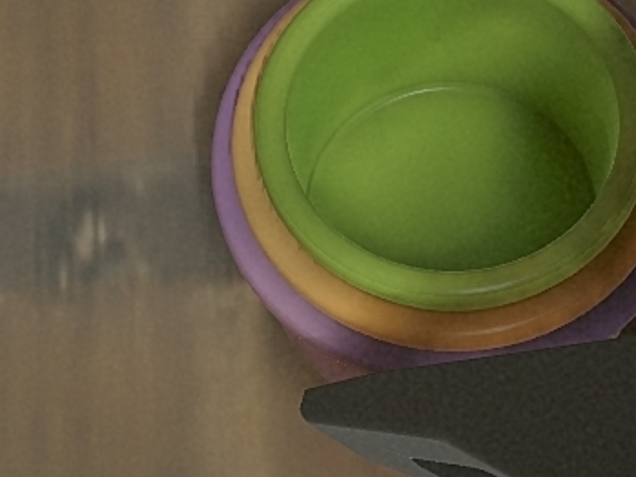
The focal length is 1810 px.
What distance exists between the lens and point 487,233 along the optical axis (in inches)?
10.17

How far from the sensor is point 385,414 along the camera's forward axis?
0.20 meters

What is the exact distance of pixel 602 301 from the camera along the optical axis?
230 millimetres

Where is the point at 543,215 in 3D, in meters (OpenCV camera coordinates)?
(0.032, -0.003, 0.259)

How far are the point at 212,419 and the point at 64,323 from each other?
27mm

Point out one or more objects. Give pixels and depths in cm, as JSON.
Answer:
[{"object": "green round container", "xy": [494, 126], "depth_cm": 26.5}]

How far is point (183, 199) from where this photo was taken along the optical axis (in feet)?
0.91

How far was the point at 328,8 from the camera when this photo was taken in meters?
0.24

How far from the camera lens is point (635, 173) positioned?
0.22 m

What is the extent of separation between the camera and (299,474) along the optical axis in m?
0.26

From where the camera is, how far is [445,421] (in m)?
0.19

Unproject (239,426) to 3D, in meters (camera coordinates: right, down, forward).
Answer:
(-0.011, 0.027, 0.263)
